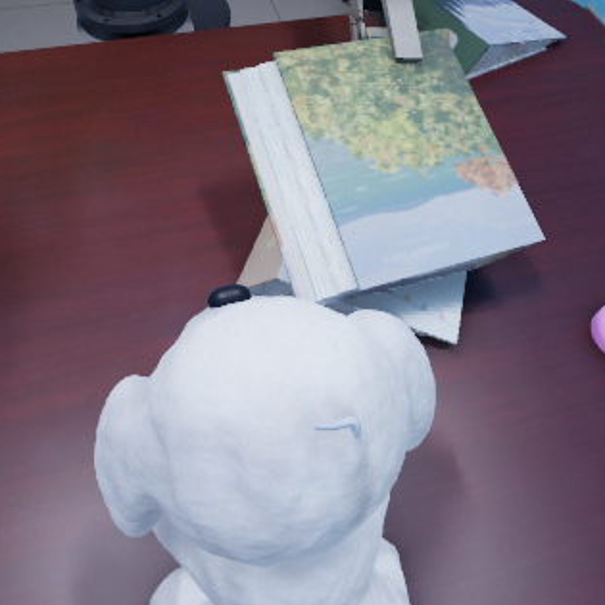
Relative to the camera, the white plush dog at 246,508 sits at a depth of 16 cm.
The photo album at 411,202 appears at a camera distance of 36 cm.
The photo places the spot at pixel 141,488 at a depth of 18 cm.
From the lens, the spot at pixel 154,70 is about 56 cm away.
